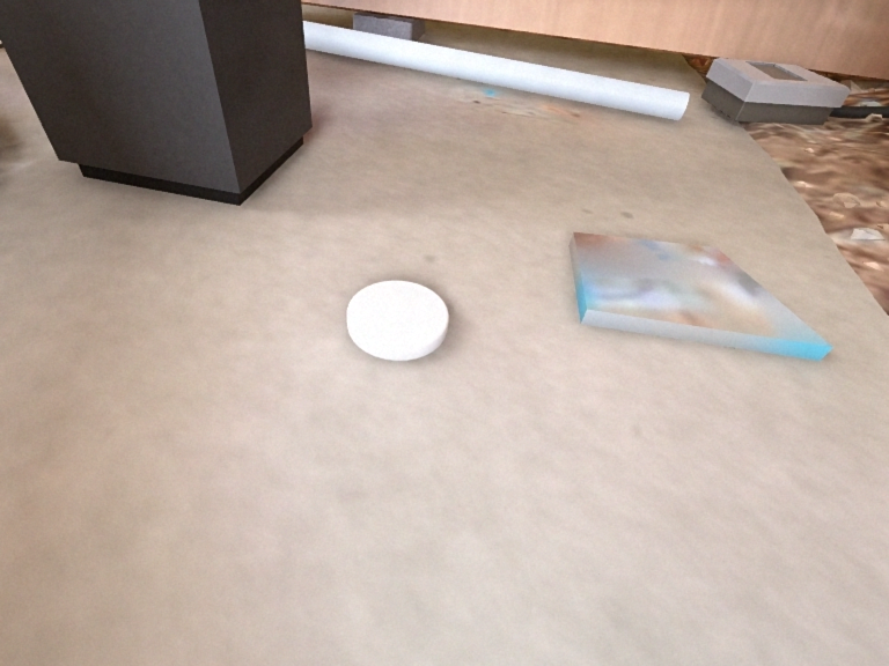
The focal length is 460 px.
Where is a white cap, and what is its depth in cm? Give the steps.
Pixel: (375, 330)
Edges: (347, 320), (448, 320)
Span in the image = 448 − 347 = 101 px
True span ≈ 4.6 cm
Depth = focal length × true span / span in the image = 460 × 4.6 / 101 = 21.0 cm
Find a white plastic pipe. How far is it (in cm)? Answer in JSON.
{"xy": [526, 78], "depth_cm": 49.9}
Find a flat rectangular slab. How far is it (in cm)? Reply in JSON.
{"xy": [685, 291], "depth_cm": 25.0}
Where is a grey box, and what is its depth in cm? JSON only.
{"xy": [761, 93], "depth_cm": 48.2}
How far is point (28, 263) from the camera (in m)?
0.226
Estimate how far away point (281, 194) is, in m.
0.298
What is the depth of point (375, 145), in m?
0.370
